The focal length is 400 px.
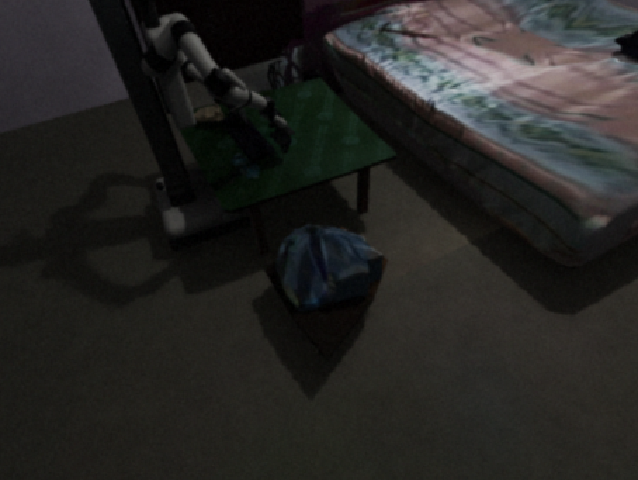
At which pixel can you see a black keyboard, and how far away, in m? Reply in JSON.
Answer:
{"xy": [245, 141], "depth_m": 2.013}

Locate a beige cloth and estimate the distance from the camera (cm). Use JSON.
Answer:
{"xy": [203, 116], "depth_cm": 220.7}

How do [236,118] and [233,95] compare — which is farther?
[236,118]

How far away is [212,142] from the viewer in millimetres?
2058

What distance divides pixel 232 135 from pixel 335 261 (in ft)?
3.045

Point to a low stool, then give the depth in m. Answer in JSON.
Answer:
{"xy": [323, 320], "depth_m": 1.592}

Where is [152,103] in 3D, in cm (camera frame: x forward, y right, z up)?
(172.5, -71.2, 58.2)

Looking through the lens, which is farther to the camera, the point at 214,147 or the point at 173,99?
the point at 214,147

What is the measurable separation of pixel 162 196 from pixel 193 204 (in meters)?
0.202

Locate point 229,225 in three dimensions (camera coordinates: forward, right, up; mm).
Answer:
(2106, -466, 73)

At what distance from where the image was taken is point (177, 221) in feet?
6.598

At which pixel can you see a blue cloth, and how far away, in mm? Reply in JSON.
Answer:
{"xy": [326, 273], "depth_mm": 1610}

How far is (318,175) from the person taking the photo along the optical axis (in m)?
1.830

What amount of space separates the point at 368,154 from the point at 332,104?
1.660 ft

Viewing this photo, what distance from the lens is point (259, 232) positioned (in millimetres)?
1956

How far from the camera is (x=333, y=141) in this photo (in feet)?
6.582

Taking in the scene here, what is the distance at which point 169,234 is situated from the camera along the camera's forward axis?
199.7cm

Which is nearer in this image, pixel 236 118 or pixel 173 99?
pixel 173 99

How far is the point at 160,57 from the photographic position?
148.7 centimetres

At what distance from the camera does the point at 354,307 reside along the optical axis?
1.625m

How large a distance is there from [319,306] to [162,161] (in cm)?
102.6
